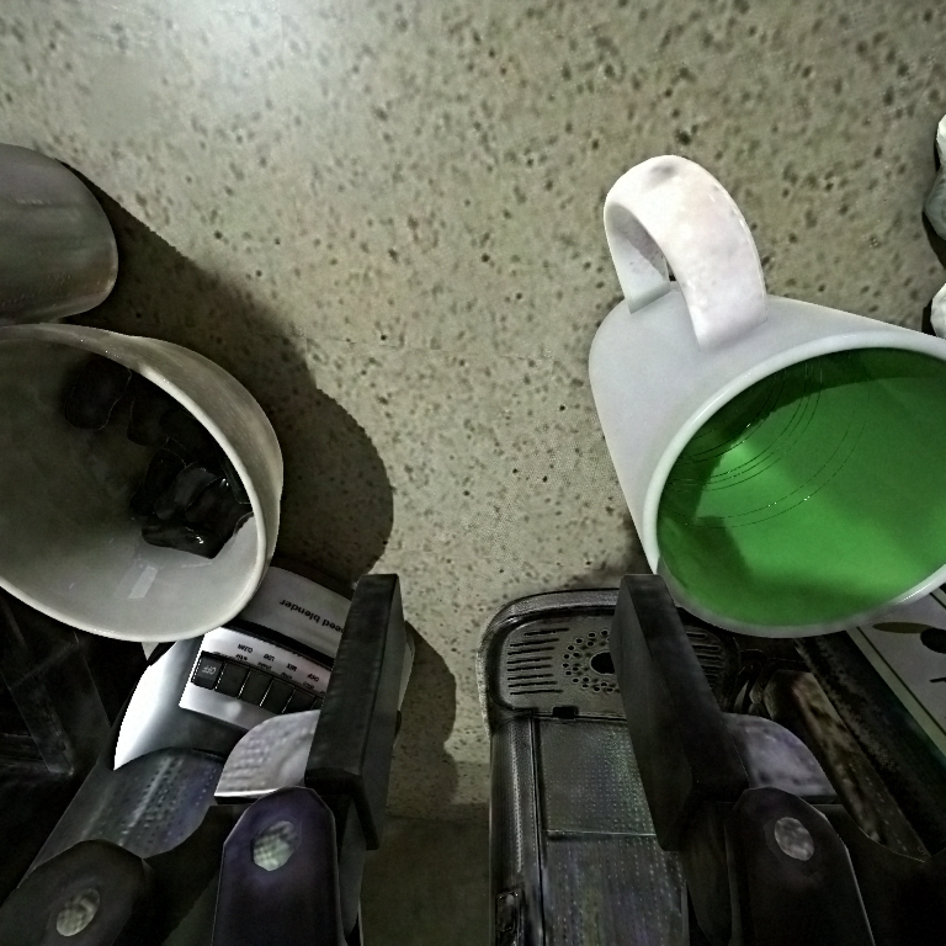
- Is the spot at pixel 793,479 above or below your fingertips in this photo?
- The spot at pixel 793,479 appears above the fingertips in the photo.
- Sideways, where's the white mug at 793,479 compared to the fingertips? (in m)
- Should be 0.110 m to the right.
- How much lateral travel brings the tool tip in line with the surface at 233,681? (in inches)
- I'd say 5.4 in to the left.
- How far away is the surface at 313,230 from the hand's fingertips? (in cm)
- I'd put it at 21.3 cm.
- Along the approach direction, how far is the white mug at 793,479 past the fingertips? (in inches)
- 3.2 in forward.
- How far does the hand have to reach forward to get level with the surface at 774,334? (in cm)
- Approximately 4.5 cm.
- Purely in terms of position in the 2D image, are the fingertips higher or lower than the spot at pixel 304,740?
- In the 2D image, the fingertips appear higher than the spot at pixel 304,740.
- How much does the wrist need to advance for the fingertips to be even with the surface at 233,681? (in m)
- Still 0.093 m.
